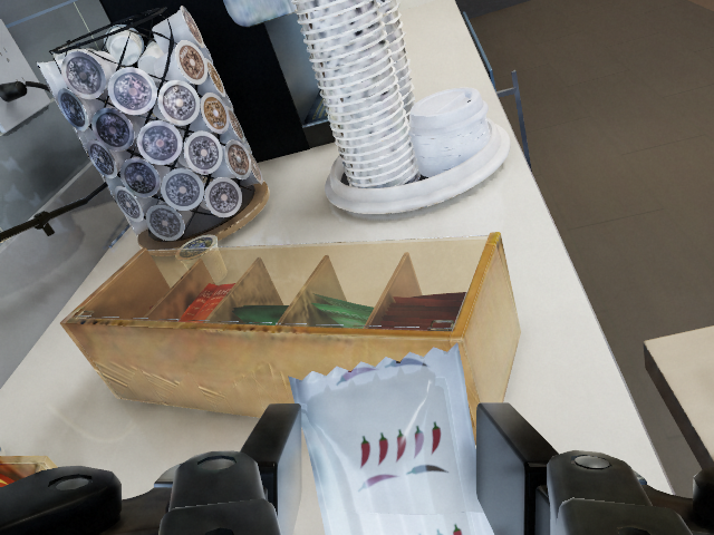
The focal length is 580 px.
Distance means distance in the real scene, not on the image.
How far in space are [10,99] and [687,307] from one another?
5.315 ft

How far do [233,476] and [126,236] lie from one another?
866mm

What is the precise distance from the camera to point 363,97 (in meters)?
0.622

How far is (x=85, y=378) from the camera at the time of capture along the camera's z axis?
59.0 cm

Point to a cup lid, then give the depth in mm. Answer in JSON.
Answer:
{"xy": [433, 114], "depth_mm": 651}

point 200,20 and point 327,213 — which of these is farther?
point 200,20

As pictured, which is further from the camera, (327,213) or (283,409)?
(327,213)

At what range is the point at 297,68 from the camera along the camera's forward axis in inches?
37.57

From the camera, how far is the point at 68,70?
63.2 cm

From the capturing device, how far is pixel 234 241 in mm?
747

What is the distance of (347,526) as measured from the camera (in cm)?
12.7

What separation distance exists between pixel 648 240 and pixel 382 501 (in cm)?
197.8

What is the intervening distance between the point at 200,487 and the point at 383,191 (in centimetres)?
60.3

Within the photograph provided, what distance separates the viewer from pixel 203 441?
1.517 ft

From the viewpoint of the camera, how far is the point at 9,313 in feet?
2.154

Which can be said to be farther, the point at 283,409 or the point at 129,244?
the point at 129,244

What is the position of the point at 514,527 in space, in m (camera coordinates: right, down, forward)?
(0.026, 0.043, 0.097)

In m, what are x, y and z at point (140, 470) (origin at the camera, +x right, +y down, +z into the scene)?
(-0.171, 0.161, 0.457)

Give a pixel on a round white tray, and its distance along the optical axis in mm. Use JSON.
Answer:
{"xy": [483, 159], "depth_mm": 667}
